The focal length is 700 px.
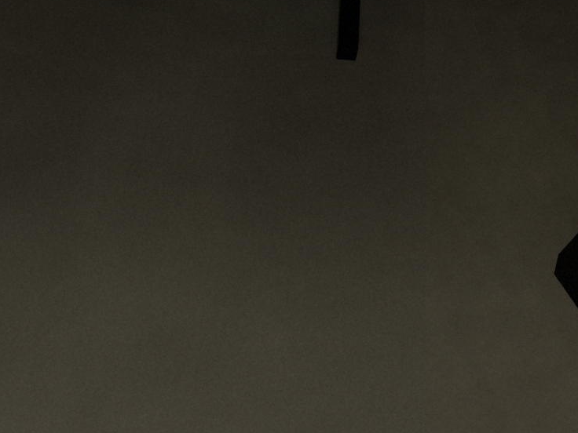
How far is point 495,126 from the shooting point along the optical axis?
1.02 meters

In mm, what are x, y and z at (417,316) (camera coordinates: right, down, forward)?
(167, 130, 910)

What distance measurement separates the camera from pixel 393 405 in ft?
2.84

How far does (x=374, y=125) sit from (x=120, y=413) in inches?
20.55

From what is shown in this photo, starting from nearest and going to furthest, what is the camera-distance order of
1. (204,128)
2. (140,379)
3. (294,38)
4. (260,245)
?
(140,379) → (260,245) → (204,128) → (294,38)

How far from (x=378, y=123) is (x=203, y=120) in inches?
10.00

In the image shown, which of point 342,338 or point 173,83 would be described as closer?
point 342,338

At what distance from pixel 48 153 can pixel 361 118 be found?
0.45m

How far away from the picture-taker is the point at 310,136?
1.00 meters

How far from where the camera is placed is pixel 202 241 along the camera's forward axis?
3.068ft

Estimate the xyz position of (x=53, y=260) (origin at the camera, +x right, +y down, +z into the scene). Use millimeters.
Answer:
(-309, 57, 917)

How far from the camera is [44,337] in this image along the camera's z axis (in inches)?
34.58

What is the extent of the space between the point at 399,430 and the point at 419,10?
63.4cm

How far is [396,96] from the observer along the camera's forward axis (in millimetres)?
1033

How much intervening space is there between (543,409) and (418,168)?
35.6cm

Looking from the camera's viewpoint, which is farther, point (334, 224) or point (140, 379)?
point (334, 224)

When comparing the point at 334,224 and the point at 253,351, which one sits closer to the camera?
the point at 253,351

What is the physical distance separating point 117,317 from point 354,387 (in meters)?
0.31

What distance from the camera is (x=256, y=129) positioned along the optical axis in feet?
3.29

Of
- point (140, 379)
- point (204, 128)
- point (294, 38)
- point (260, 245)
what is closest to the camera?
point (140, 379)

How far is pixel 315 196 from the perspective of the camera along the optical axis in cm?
96.7

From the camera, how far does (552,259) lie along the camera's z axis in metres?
0.95

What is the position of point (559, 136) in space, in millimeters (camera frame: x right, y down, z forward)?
(394, -116, 1020)
